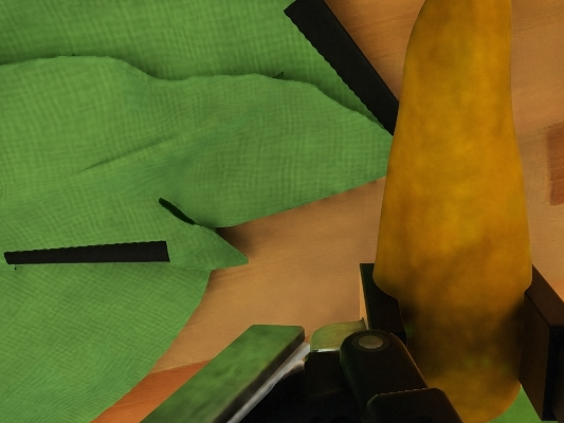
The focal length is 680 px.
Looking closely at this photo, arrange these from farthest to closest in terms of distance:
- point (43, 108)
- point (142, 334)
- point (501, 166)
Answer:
point (142, 334) → point (43, 108) → point (501, 166)

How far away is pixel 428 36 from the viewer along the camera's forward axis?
0.128 m

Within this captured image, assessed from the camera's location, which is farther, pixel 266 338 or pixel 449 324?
pixel 449 324

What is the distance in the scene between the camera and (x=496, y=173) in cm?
13.8

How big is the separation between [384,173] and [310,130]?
2.6 centimetres

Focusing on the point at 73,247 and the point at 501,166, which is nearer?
the point at 501,166

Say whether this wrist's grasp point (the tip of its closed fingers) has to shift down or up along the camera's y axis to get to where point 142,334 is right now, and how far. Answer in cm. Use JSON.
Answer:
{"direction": "down", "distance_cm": 2.1}

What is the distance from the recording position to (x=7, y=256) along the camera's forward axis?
0.664ft

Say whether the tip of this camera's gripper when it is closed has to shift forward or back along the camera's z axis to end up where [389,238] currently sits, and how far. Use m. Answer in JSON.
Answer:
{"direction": "back", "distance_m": 0.025}

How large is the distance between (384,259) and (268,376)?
1.83 inches

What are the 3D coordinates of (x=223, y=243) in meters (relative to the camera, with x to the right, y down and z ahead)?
(-0.018, 0.010, 0.207)

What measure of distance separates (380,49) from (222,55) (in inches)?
1.71

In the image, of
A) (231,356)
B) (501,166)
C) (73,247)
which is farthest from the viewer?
(73,247)

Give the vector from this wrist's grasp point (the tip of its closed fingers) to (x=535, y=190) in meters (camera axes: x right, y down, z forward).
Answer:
(0.041, -0.027, 0.045)

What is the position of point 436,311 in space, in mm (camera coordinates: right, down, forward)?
(32, 21, 140)

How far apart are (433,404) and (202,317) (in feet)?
0.478

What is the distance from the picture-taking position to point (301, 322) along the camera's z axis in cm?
23.7

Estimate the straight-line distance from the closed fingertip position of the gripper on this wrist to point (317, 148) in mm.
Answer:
53

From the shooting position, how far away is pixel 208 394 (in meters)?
0.103

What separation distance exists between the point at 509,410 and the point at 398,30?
11.0cm

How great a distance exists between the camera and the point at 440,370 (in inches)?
5.65

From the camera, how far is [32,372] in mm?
226

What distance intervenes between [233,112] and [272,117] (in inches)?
0.43

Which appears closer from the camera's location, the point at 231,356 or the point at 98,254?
the point at 231,356

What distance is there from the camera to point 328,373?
0.124 m

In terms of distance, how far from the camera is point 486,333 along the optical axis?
14.1 centimetres

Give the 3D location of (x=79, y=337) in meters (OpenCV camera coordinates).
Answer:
(-0.066, 0.041, 0.223)
